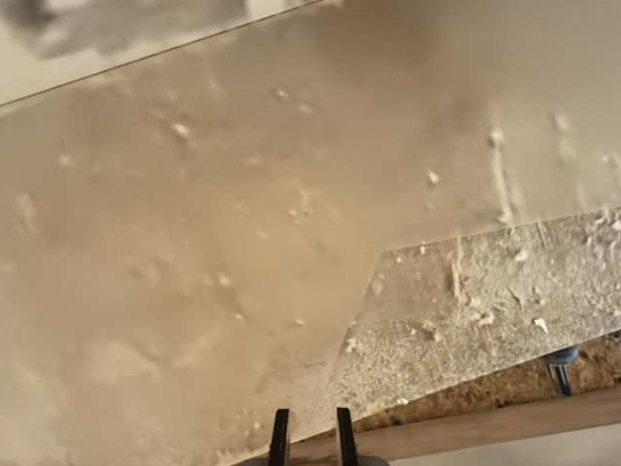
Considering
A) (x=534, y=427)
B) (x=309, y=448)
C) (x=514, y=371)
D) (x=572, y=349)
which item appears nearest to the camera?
(x=572, y=349)

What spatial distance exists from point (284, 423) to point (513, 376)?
1.177 ft

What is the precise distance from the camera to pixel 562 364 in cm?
34.0

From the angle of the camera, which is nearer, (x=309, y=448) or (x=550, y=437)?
(x=550, y=437)

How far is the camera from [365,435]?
40.4cm

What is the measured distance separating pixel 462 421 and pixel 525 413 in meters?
0.07

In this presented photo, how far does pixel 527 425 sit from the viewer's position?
0.36 metres

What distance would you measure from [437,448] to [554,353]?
0.16 m

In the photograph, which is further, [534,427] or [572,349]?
[534,427]

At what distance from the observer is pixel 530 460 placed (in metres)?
0.34

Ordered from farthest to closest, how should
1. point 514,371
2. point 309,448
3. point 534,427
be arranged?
point 309,448
point 514,371
point 534,427

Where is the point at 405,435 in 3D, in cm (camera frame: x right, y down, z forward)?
(11.4, 24.2, 38.7)

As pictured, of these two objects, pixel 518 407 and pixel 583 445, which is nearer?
pixel 583 445

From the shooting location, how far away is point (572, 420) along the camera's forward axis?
1.140 ft

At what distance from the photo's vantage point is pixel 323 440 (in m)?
0.41

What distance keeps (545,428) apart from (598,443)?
0.05 meters

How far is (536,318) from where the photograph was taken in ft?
0.79

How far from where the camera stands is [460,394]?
394 mm

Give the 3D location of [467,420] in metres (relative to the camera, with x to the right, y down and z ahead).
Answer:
(0.188, 0.222, 0.386)

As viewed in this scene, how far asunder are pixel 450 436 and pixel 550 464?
0.322 feet

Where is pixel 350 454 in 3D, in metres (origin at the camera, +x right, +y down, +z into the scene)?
(0.016, 0.084, 0.124)

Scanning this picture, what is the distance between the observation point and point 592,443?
1.095ft

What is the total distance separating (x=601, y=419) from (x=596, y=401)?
0.03m
